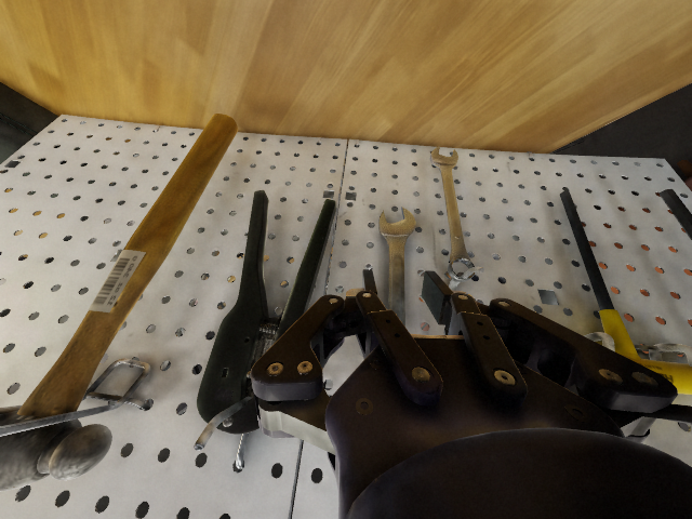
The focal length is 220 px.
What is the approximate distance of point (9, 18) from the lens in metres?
0.226

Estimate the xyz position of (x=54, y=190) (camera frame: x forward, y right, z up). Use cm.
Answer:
(24.8, -33.0, 7.8)

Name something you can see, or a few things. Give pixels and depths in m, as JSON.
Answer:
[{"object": "hammer", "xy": [87, 354], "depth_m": 0.133}, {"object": "small wrench", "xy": [435, 158], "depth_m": 0.244}, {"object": "large wrench", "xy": [397, 253], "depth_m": 0.202}]

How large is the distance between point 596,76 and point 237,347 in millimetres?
414

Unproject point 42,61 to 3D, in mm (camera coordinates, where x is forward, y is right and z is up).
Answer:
(256, -354, 231)

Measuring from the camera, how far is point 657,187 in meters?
0.258

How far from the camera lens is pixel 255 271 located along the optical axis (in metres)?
0.176

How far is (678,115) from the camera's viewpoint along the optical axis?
85.6 cm

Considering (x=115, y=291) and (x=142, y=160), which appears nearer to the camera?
(x=115, y=291)

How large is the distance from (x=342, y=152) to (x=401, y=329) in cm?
26.1

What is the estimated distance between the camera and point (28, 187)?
24.8cm

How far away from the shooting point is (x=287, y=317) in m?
0.161

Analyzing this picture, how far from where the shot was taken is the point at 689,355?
0.153 meters

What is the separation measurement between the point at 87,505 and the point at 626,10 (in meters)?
0.529

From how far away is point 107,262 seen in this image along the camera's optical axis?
21.1 cm

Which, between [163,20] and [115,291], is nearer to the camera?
[115,291]

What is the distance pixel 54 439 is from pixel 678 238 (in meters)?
0.518

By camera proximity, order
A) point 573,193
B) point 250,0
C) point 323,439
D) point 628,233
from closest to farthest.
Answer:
point 323,439
point 250,0
point 628,233
point 573,193
